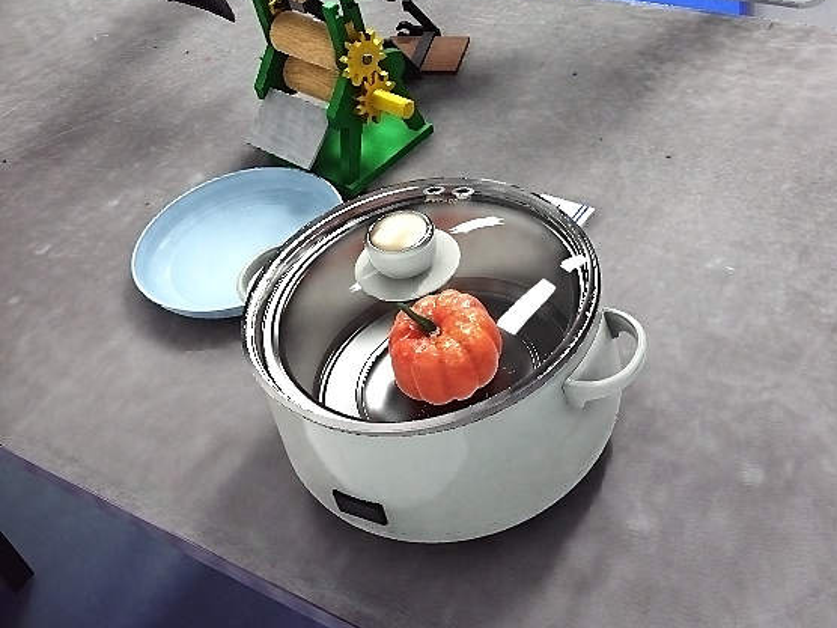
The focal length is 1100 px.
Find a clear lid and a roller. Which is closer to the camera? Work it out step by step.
Clear lid: at (490, 291), depth ~ 68.9 cm
Roller: at (286, 38), depth ~ 102.5 cm
Compare the depths: 68.9 < 102.5
Closer to the camera: clear lid
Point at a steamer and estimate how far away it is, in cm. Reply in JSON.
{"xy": [508, 467], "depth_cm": 68.3}
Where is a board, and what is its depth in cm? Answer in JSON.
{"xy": [443, 54], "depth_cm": 119.8}
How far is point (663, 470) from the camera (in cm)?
76.3
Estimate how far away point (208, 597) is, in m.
1.653
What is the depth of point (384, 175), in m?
1.069
